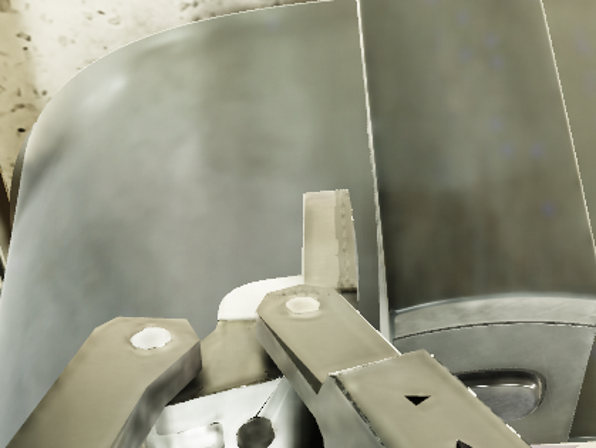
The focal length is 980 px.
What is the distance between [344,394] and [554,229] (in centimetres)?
7.1

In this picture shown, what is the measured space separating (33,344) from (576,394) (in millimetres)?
127

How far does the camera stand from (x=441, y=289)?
0.499 ft

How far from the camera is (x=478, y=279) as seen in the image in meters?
0.152

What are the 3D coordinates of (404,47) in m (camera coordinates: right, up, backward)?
(0.019, 0.031, -0.176)

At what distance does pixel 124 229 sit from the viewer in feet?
0.782

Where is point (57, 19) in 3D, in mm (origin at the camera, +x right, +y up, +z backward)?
(-73, 62, -304)

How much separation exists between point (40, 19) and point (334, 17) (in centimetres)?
9.4

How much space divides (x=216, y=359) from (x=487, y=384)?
2.38 inches

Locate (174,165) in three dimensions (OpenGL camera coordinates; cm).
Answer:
(-3.1, 1.4, -24.7)

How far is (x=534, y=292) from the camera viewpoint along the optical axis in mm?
150

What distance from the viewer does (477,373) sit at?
165 millimetres

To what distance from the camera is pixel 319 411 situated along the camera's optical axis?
0.342 feet

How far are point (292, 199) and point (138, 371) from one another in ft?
0.408

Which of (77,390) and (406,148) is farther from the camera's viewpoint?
(406,148)

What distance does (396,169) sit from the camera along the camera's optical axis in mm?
165

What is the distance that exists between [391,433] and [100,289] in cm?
15.0

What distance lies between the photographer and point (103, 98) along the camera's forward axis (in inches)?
10.91

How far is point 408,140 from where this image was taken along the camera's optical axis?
0.547 feet
